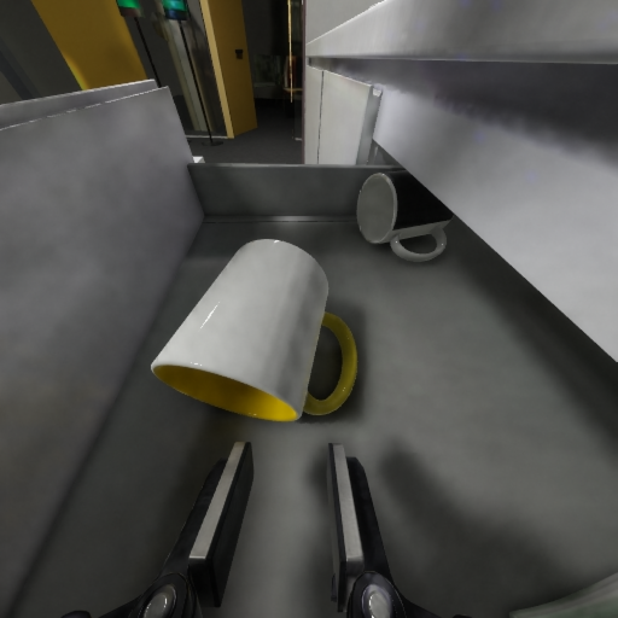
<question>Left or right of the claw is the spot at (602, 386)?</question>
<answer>The spot at (602, 386) is positioned to the gripper's right.</answer>
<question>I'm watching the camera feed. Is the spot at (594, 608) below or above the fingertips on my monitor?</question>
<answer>The spot at (594, 608) appears below the fingertips in the image.</answer>
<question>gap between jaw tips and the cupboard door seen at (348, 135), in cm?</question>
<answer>The Euclidean distance from the gripper fingertips to the cupboard door seen at (348, 135) is 44.6 cm.</answer>
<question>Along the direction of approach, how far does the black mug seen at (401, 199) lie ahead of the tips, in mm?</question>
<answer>The approach depth from the fingertips to the black mug seen at (401, 199) is about 170 mm.</answer>
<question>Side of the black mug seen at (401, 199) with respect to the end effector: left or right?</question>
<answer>The lateral correction needed for the black mug seen at (401, 199) is to the right.</answer>
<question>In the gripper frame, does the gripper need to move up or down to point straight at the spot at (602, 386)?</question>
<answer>In gripper coordinates, the vertical direction toward the spot at (602, 386) is down.</answer>
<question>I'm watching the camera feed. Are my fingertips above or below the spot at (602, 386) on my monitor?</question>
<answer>In the photo, the fingertips are below the spot at (602, 386).</answer>
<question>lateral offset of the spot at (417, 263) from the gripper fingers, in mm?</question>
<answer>The arm's lateral step to align the jaws with the spot at (417, 263) is 146 mm right.</answer>
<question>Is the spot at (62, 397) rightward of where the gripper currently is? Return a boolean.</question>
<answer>False</answer>
